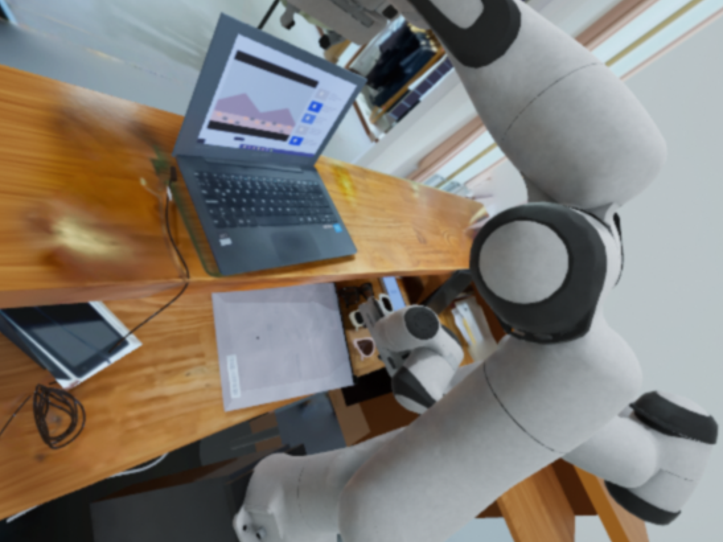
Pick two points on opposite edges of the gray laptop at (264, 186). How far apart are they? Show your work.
Actual size ≈ 36.2 cm
Opposite edges: (260, 269), (274, 35)
Apparent size = sqrt((274 - 260)^2 + (269 - 35)^2) = 234 px
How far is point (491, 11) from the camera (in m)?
0.311
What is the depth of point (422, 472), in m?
0.373
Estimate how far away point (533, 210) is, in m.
0.281
